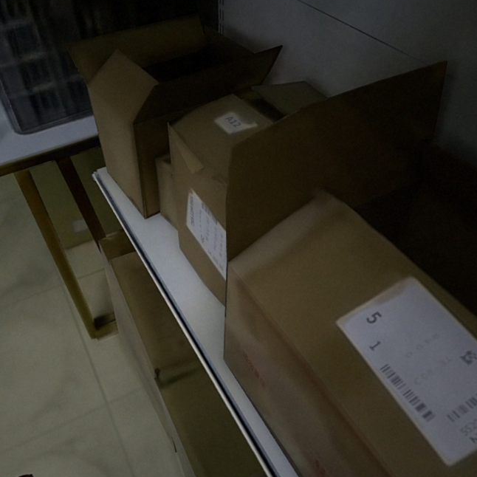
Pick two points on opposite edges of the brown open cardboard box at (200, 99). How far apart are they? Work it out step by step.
True span ~ 29.5 cm
Endpoints: (98, 133), (265, 78)
Apparent span = sqrt((265 - 98)**2 + (133 - 78)**2) = 176 px
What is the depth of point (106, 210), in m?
1.688
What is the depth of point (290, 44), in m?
0.658
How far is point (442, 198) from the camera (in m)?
0.496
